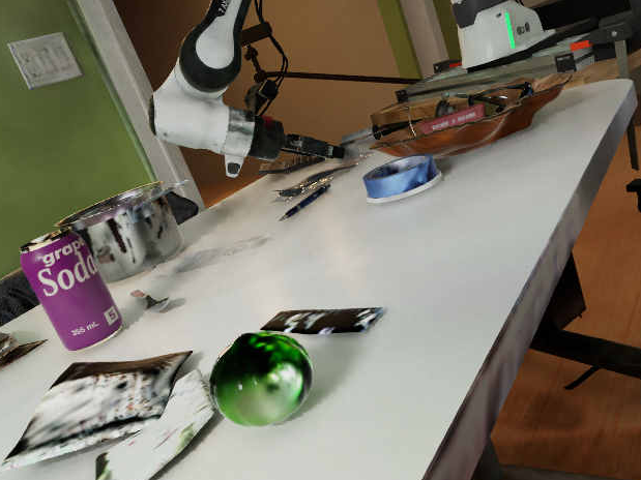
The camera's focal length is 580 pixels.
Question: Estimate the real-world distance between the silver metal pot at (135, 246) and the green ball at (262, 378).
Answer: ~22.0in

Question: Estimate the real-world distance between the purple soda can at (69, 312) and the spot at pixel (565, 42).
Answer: ~45.9in

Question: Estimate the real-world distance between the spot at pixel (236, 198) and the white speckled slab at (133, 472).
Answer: ~34.3in

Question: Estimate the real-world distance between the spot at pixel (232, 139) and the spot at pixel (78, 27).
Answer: ~36.9in

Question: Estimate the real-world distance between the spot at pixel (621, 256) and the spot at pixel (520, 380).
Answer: ~28.0in

